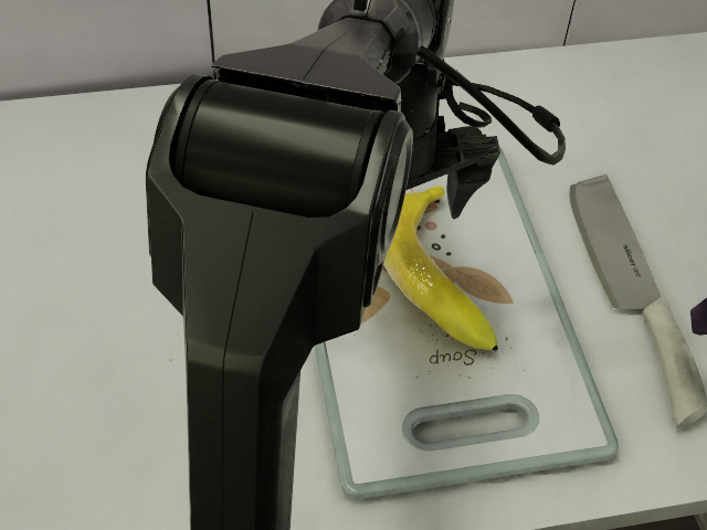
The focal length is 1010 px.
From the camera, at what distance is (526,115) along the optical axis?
1.07m

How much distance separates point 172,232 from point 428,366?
48.3 centimetres

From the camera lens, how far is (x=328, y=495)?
779 mm

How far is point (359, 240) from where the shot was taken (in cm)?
37.9

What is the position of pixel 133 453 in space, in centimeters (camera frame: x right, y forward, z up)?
(-17.5, 79.8, -14.9)

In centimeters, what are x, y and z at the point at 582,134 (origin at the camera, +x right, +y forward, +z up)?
(24.1, 105.7, 13.8)

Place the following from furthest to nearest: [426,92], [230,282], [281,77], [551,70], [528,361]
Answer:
1. [551,70]
2. [528,361]
3. [426,92]
4. [281,77]
5. [230,282]

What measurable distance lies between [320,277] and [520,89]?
2.514ft

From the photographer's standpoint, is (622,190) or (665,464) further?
(622,190)

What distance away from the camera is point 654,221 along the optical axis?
3.209 ft

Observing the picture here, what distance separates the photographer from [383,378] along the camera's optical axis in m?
0.84

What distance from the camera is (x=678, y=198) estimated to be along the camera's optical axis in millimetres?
1000

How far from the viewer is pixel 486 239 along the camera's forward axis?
0.94 m

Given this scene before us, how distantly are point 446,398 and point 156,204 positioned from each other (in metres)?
0.48

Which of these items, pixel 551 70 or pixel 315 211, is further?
pixel 551 70

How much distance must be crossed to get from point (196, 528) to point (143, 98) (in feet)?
2.33

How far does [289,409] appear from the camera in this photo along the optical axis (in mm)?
428
